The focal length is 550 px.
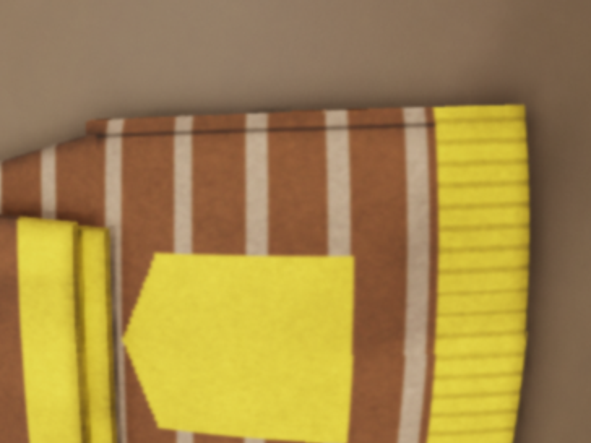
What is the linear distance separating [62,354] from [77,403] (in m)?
0.02

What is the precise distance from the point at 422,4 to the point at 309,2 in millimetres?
41

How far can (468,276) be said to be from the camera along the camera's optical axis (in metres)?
0.18

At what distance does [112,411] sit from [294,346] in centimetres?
7.2

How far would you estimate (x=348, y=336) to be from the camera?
0.596ft

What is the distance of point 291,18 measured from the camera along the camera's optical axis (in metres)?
0.19

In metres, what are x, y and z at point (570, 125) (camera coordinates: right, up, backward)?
(0.100, 0.031, -0.180)

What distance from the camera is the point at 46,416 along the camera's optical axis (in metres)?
0.18

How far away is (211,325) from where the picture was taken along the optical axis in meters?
0.19

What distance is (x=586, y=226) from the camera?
0.18 meters

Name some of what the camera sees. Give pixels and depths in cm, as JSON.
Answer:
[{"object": "brown striped cloth", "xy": [271, 301], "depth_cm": 18.3}]

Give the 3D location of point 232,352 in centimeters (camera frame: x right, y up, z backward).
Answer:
(-2.0, -4.5, -18.5)

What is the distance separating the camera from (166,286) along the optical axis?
7.34 inches

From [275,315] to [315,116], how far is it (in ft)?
0.22

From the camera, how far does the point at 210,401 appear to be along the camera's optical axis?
0.19 meters
